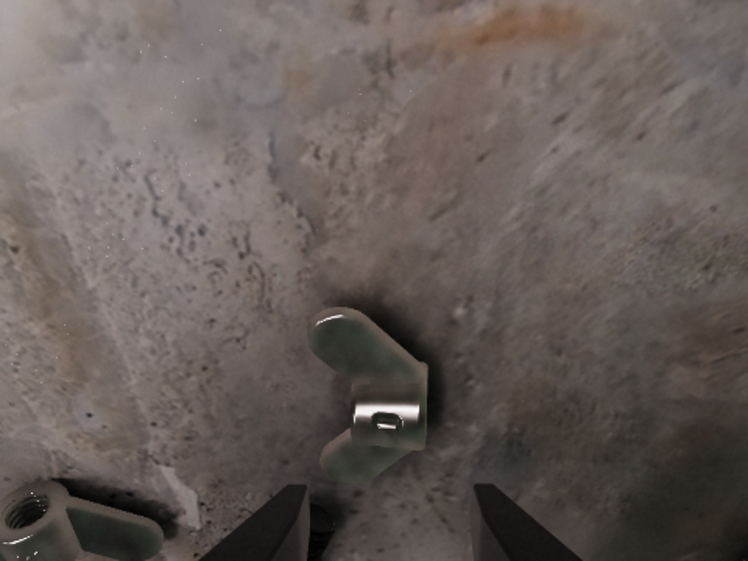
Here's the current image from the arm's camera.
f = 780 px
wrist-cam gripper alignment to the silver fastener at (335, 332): left: 0.4 inches, up: 0.9 inches
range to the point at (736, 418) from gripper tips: 3.7 inches
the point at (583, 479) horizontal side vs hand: right
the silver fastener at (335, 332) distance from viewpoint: 6.2 inches
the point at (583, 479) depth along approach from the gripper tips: 1.6 inches
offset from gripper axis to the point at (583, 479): right: 1.9 inches, down: 1.1 inches
